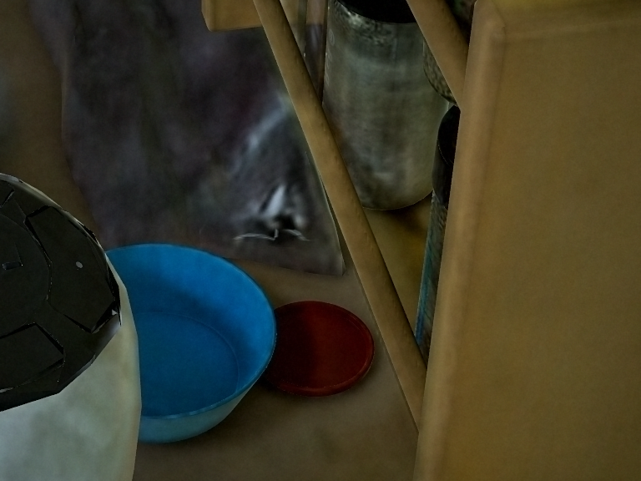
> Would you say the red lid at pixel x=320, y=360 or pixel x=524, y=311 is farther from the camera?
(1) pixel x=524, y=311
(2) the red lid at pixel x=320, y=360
2
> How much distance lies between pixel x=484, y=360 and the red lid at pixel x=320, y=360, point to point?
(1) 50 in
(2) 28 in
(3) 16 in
3
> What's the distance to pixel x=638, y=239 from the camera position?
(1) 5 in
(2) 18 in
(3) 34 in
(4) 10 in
2
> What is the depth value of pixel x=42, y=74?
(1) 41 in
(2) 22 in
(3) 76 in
1
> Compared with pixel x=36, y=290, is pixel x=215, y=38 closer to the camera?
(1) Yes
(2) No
2
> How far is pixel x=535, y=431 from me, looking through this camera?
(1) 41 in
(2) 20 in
2
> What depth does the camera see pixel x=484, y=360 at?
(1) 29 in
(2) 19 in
2
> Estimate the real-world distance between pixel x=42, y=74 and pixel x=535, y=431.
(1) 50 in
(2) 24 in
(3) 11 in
2
